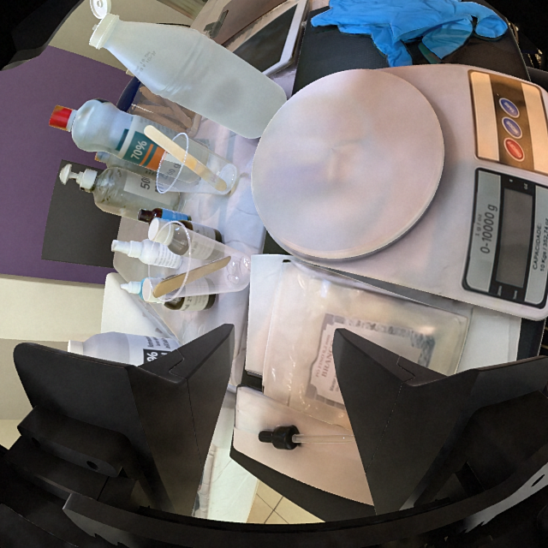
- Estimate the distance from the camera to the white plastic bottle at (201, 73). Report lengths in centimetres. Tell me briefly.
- Somewhere near 20.1 cm.
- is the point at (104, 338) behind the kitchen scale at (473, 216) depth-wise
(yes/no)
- Yes.
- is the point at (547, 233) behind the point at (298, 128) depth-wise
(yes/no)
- No.
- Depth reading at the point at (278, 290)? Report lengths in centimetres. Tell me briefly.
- Approximately 22.7 cm.
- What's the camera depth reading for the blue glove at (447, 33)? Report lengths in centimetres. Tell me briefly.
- 13.4 cm from the camera.
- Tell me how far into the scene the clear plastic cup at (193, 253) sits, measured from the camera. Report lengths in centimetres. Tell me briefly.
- I'd say 21.7 cm.
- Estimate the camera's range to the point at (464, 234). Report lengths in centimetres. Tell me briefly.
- Looks like 12.7 cm.
